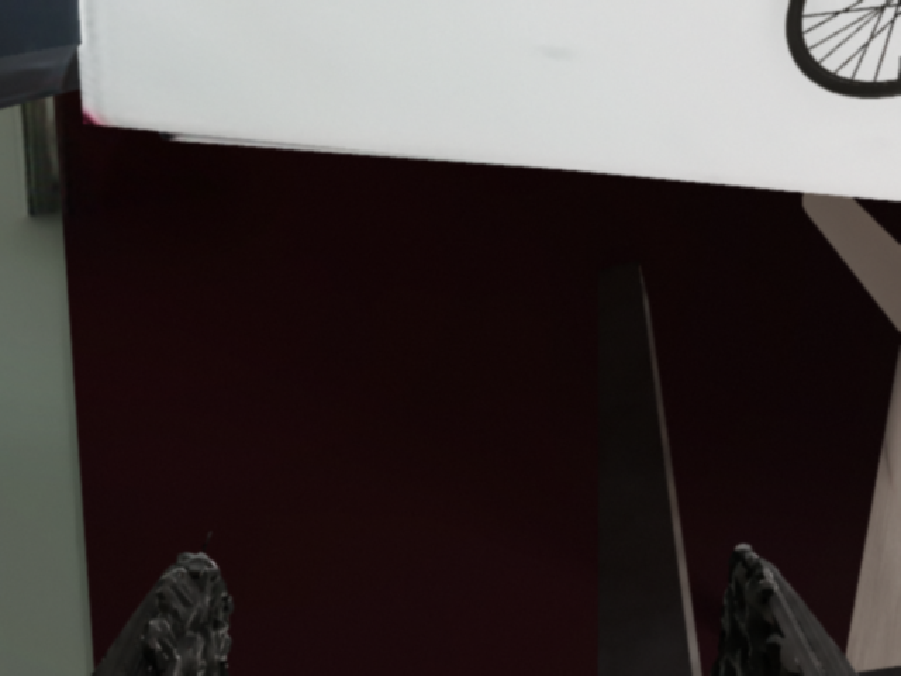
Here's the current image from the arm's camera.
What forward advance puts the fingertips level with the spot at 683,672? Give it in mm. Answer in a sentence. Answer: Ignoring sideways offset, the spot at 683,672 is ahead of the fingertips along the tool axis by 159 millimeters.
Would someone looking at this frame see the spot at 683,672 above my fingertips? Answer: No.
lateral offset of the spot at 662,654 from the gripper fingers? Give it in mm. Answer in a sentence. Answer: Measured left/right from the fingertips, the spot at 662,654 sits 94 millimeters right.
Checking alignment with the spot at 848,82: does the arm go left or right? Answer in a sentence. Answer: To bring the tool in line with the spot at 848,82, nudge it right.
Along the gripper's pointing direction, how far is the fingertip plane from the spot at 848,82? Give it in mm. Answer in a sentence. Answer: The approach-axis offset between the TCP and the spot at 848,82 is 194 millimeters.
